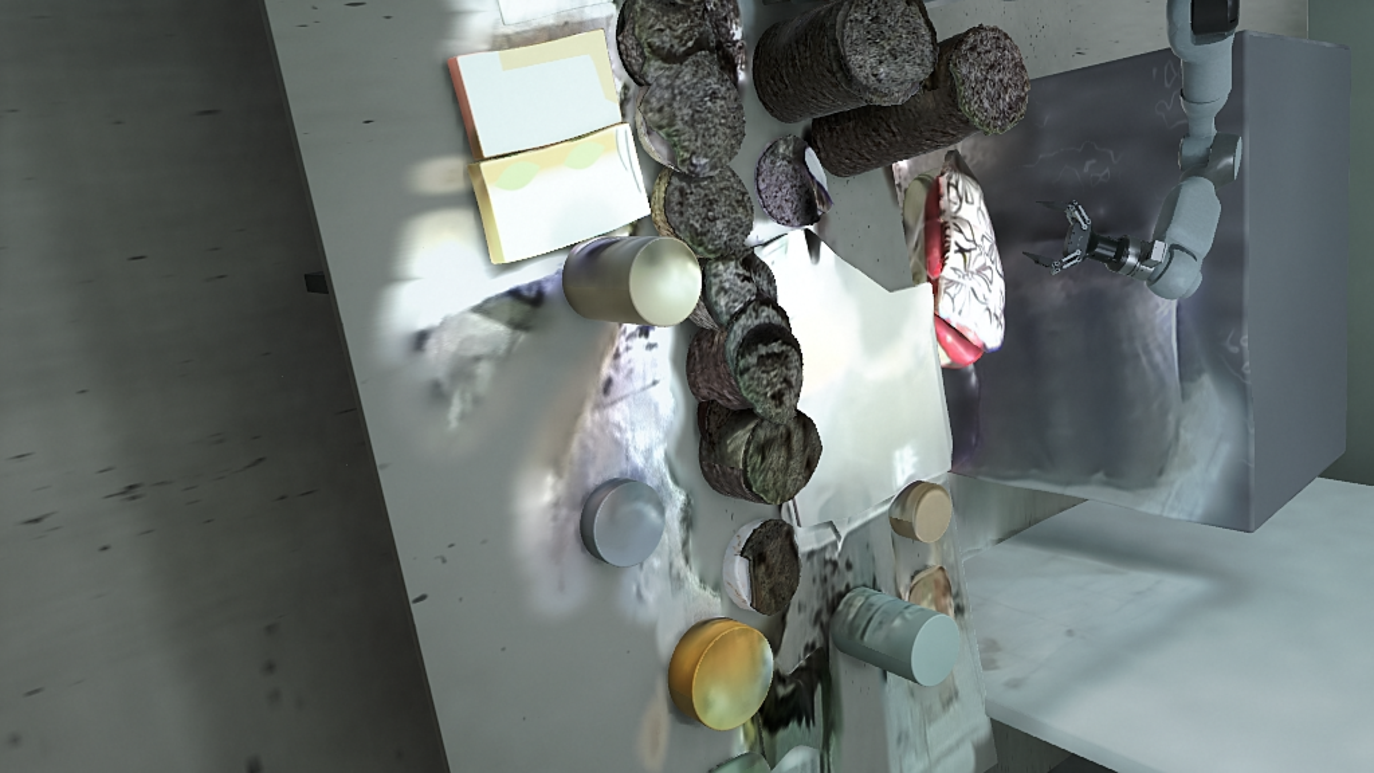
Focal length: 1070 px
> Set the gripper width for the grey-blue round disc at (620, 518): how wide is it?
0.17 metres
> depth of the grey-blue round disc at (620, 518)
2.04 metres
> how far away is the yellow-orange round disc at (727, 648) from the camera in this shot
2.20 metres
